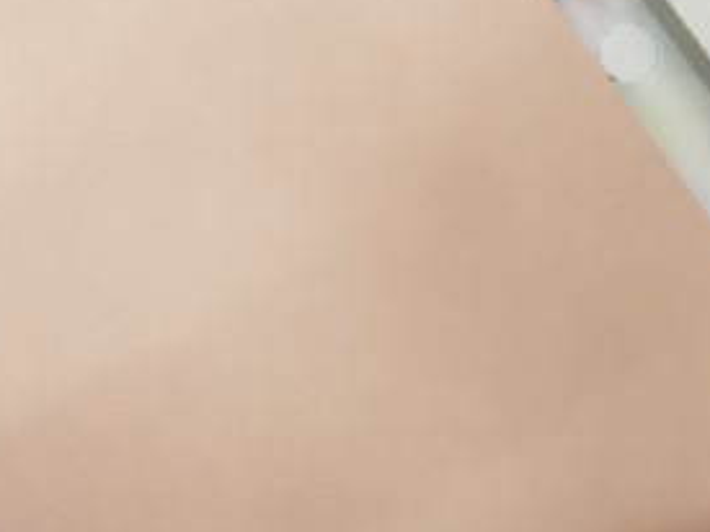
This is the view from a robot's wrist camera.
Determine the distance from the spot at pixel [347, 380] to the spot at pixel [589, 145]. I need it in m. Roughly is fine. Around 0.03 m.
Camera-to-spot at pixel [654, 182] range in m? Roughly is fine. Around 0.07 m.
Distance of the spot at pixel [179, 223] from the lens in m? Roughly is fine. Around 0.06 m.
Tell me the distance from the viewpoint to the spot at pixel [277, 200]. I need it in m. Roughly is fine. Around 0.06 m.
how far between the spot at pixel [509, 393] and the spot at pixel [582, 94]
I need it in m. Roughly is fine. Around 0.03 m.
